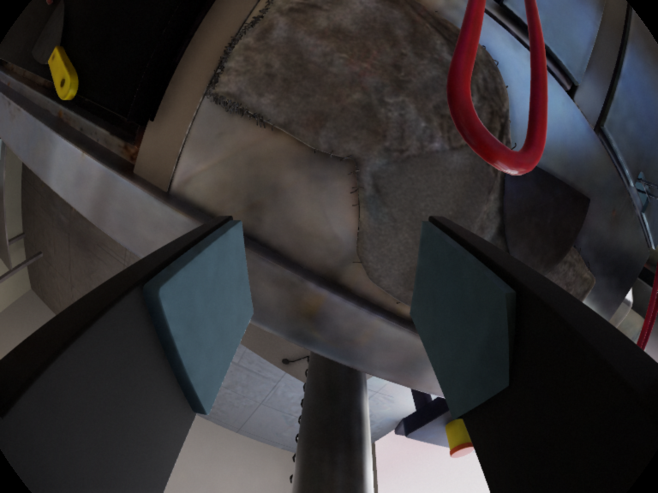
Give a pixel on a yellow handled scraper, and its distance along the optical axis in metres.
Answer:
[71, 90], 0.155 metres

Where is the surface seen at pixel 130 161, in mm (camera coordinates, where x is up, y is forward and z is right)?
(91, 220, -213)

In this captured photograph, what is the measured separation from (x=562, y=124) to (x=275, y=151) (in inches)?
10.79

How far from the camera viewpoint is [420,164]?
0.627 feet

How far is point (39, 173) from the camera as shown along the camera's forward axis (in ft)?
0.606

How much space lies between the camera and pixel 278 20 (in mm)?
147

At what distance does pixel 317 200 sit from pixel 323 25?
14.3cm

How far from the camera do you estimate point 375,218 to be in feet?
0.688

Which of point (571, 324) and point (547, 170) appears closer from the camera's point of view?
point (571, 324)

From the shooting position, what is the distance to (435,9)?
0.144 metres

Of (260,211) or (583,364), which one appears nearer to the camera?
(583,364)

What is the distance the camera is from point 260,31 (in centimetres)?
15.4

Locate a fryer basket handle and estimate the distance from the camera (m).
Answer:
(460, 105), 0.058 m

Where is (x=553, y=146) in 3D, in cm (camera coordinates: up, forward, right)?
(9.5, 17.8, 21.5)

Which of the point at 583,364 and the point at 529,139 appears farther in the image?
the point at 529,139

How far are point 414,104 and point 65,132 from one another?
0.378 meters

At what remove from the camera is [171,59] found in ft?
0.549

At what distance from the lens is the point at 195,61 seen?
0.553 ft

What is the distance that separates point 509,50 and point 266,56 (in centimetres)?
20.7
